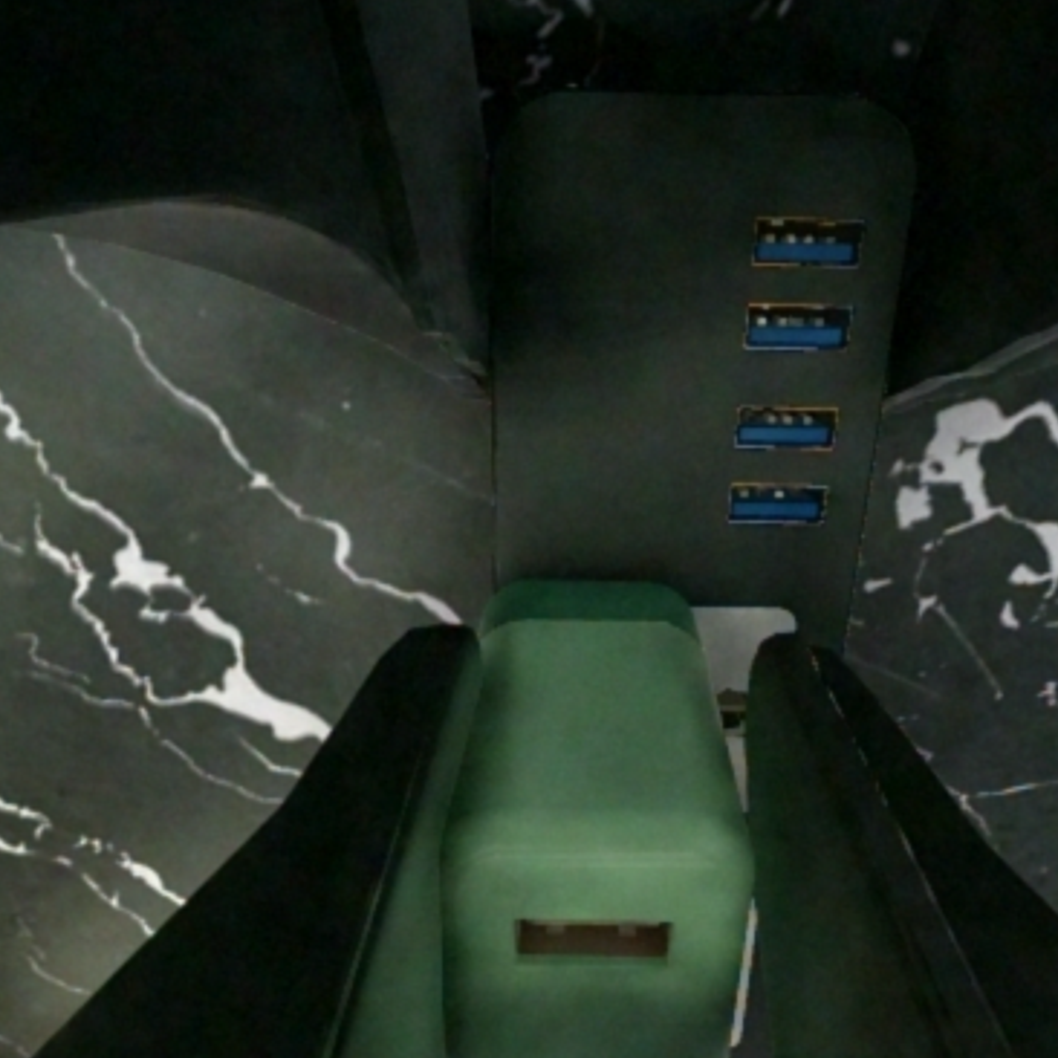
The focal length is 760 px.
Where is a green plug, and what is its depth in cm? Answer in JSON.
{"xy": [614, 961], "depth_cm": 6.2}
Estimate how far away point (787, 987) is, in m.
0.063
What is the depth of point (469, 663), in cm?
7.0
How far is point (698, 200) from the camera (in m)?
0.085
